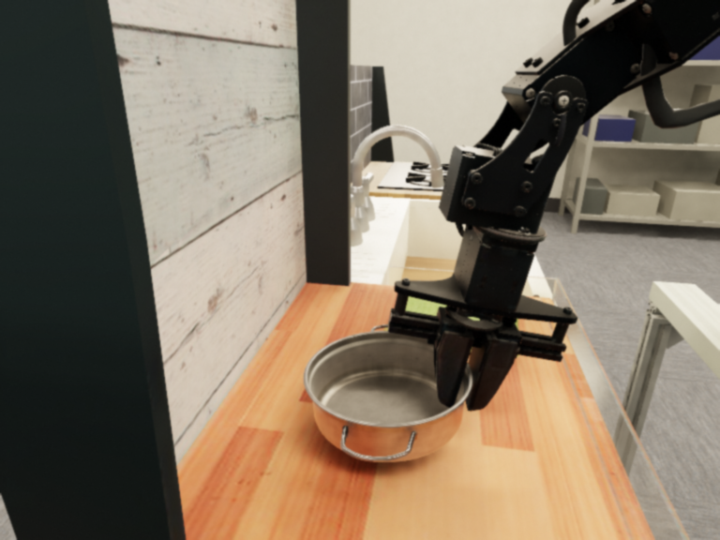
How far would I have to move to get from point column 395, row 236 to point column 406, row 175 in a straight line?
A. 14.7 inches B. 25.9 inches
A. 14.7 inches

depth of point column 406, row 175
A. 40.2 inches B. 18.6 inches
A. 40.2 inches

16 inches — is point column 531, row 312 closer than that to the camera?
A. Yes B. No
A. Yes

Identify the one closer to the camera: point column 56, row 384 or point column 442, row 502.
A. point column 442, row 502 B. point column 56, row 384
B. point column 56, row 384

